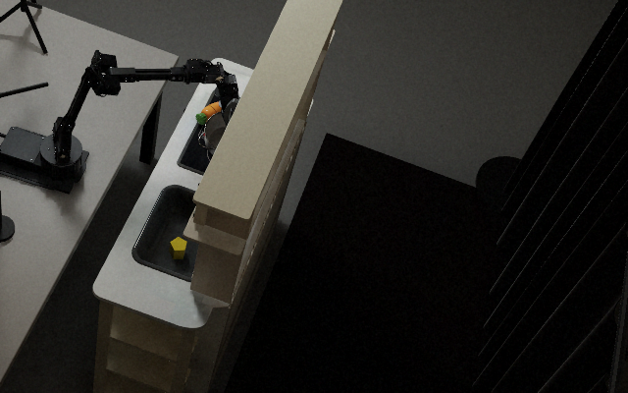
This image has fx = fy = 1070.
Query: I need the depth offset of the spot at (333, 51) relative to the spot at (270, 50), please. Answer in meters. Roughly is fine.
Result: 1.4 metres
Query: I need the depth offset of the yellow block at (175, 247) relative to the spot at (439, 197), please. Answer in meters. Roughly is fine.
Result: -0.9 metres
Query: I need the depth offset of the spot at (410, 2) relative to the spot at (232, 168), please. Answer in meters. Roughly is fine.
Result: 1.8 metres
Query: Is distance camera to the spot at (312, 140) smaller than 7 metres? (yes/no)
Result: Yes
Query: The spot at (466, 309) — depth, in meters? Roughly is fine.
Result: 3.2 metres
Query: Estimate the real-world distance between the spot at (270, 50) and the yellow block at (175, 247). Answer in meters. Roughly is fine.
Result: 0.5 metres
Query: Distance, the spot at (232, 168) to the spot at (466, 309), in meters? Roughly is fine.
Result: 1.3 metres
